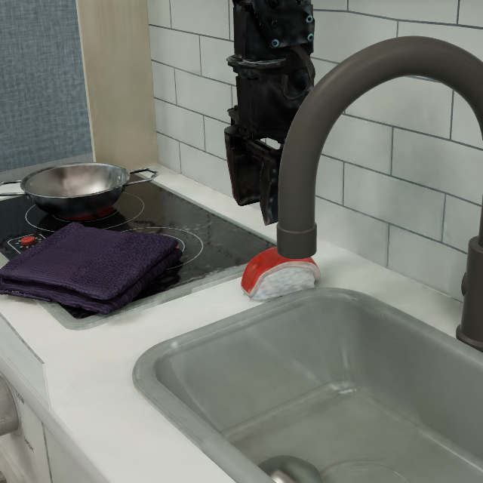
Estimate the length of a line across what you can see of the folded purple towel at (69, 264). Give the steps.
Actual size ≈ 10.6 cm
Edge pixels: (13, 257), (155, 277)
Size in pixels = √((155 − 13)² + (277 − 257)²) = 143 px
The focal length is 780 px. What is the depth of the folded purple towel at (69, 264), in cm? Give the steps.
Distance from the camera = focal length × actual size ÷ size in pixels = 780 × 10.6 ÷ 143 = 57.8 cm
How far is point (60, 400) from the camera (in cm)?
45.0
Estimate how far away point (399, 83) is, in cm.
53.9
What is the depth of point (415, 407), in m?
0.52
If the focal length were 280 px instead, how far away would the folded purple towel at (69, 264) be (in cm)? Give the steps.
Distance from the camera = focal length × actual size ÷ size in pixels = 280 × 10.6 ÷ 143 = 20.8 cm
